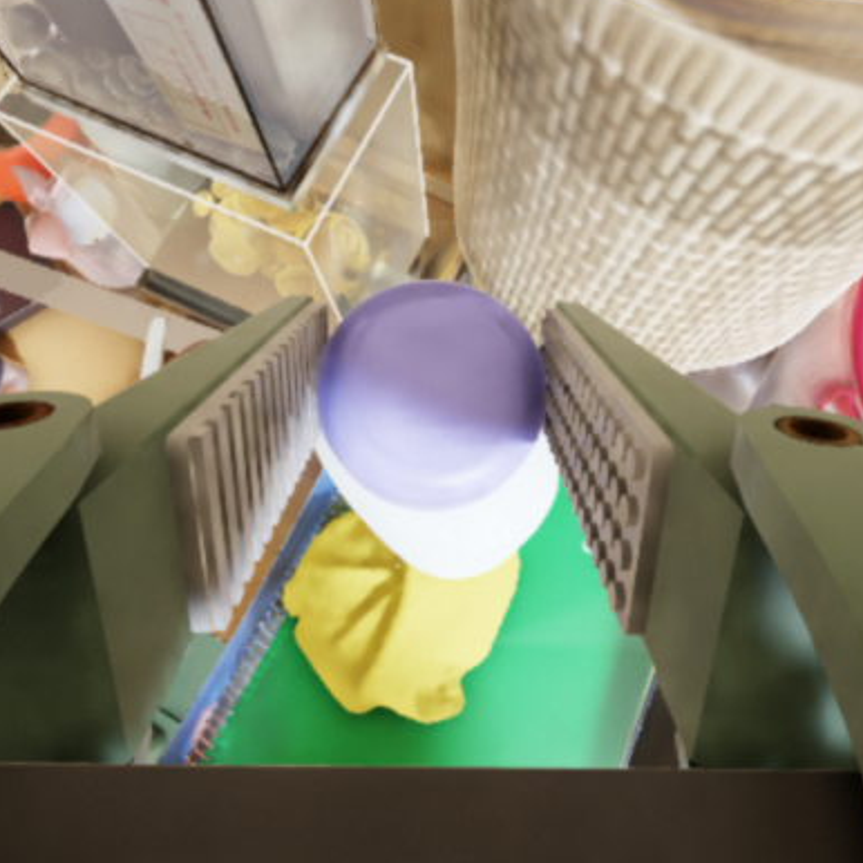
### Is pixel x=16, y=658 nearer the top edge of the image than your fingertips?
no

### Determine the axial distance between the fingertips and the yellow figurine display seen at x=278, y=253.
around 229 mm

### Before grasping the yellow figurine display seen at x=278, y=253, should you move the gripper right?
no

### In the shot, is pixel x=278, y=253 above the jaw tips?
yes

